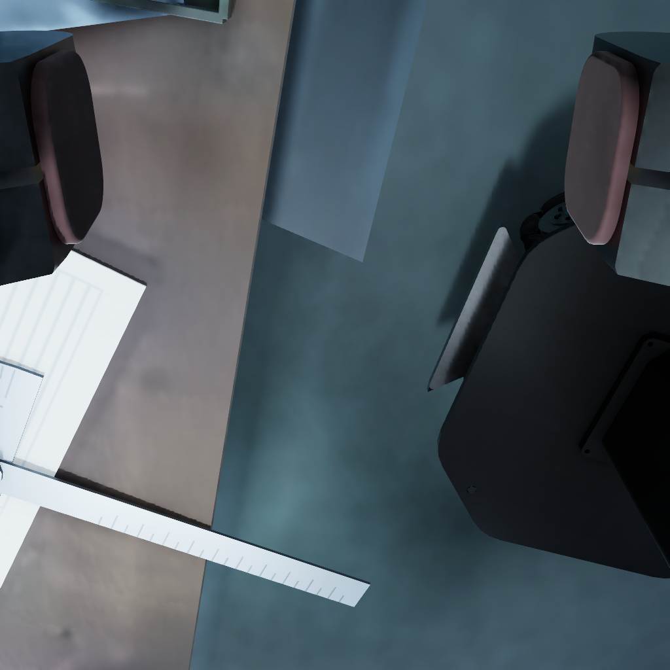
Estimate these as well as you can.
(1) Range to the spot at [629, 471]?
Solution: Its depth is about 826 millimeters.
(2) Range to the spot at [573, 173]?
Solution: Its depth is about 138 millimeters.
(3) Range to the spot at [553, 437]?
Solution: Its depth is about 912 millimeters.
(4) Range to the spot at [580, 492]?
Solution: Its depth is about 954 millimeters.
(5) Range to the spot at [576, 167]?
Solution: Its depth is about 136 millimeters.
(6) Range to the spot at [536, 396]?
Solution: Its depth is about 883 millimeters.
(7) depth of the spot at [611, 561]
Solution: I'd say 1012 millimeters.
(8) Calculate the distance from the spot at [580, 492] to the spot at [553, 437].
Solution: Estimated: 101 millimeters.
